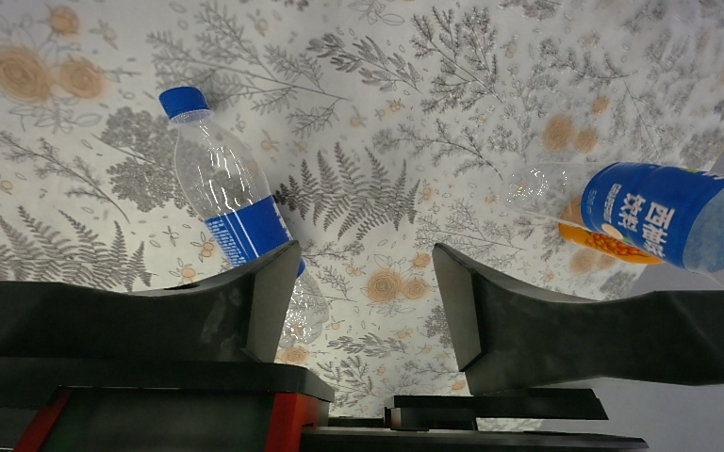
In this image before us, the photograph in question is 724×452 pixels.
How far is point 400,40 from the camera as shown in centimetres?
22.4

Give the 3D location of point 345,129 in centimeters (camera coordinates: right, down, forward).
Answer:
(-1.6, -9.5, 23.8)

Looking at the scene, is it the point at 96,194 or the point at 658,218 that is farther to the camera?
the point at 96,194

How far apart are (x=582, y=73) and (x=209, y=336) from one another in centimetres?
39.1

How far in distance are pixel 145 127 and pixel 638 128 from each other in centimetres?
52.7

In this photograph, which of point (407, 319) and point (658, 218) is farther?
point (407, 319)

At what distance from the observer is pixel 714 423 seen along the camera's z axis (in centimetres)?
31.0

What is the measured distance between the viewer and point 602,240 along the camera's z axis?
0.257m

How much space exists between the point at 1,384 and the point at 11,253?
1.118 ft

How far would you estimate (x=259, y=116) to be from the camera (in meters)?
0.224

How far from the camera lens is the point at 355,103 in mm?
233

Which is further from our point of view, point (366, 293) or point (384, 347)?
point (384, 347)

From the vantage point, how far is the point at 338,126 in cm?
23.7

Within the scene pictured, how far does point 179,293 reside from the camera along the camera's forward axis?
0.064 metres

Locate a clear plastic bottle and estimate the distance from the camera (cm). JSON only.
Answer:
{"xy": [238, 223], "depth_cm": 19.0}

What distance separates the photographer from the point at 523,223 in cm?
30.1

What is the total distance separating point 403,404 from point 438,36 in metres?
0.286

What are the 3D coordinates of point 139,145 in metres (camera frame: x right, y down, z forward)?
(-0.199, -0.072, 0.216)
